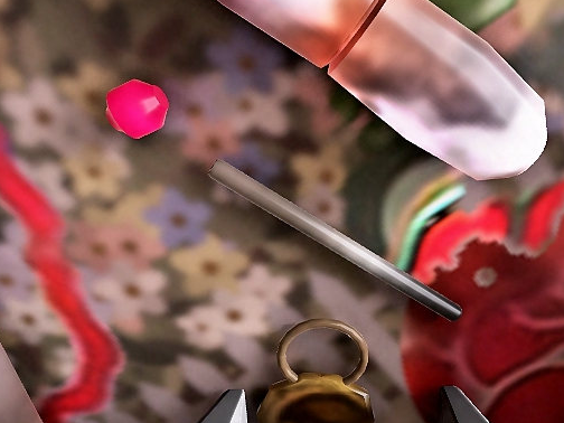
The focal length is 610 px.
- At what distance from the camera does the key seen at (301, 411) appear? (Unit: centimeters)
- Approximately 10.7 cm.
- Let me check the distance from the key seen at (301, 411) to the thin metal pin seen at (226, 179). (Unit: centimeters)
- My estimate is 4.5 cm.
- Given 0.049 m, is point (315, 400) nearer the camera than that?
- No.
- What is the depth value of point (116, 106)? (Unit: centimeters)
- Approximately 8.1 cm.
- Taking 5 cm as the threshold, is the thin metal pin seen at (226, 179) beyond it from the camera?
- Yes.
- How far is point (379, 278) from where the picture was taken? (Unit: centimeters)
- Around 9.3 cm.
